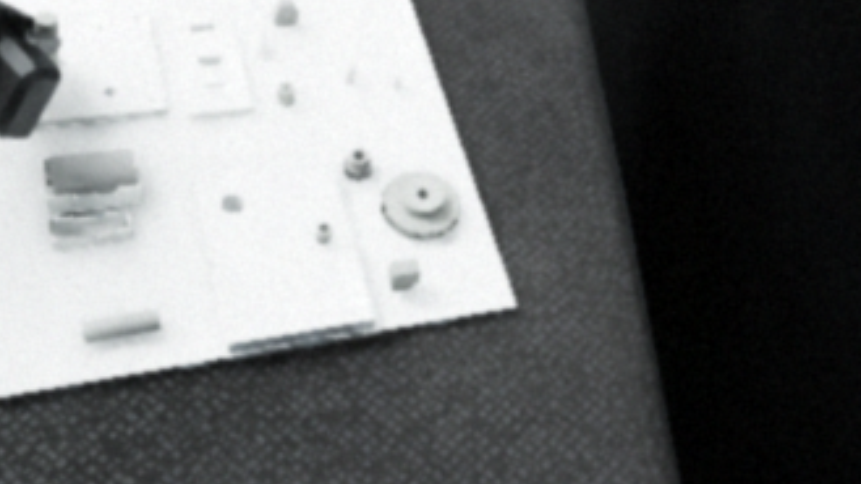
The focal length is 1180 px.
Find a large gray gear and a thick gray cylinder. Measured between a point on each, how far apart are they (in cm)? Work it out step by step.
Large gray gear: at (401, 210), depth ≈ 92.3 cm
Thick gray cylinder: at (100, 176), depth ≈ 86.0 cm
Offset in the image plane ≈ 21.2 cm
Depth offset = 92.3 − 86.0 = 6.3 cm
Total distance = √(offset in the image plane² + depth offset²) = √(21.2² + 6.3²) = 22.1 cm
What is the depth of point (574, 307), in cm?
92.6
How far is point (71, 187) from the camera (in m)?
0.854
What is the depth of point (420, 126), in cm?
98.8
